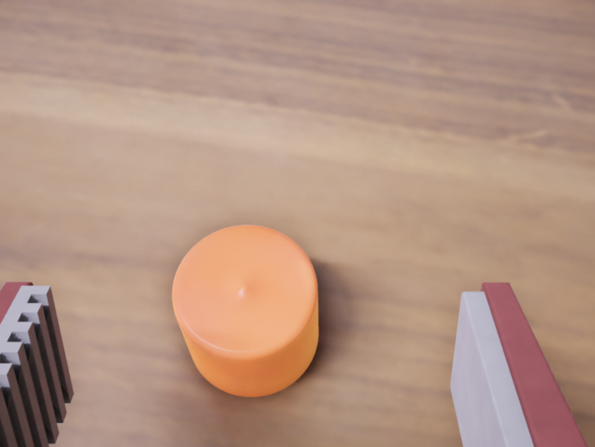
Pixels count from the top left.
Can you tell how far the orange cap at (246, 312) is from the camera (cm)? From where the picture was taken, the orange cap at (246, 312) is about 13.9 centimeters away.
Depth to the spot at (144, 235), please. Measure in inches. In camera coordinates, the spot at (144, 235) has a depth of 6.8 inches.
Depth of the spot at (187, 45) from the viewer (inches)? The spot at (187, 45) lies at roughly 7.8 inches from the camera.
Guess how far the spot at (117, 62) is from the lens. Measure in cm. The camera is separated from the spot at (117, 62) by 19.6 centimeters.
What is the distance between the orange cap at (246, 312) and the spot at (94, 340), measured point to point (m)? The real-world distance between the orange cap at (246, 312) and the spot at (94, 340) is approximately 0.042 meters.
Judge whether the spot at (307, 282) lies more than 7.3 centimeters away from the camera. yep
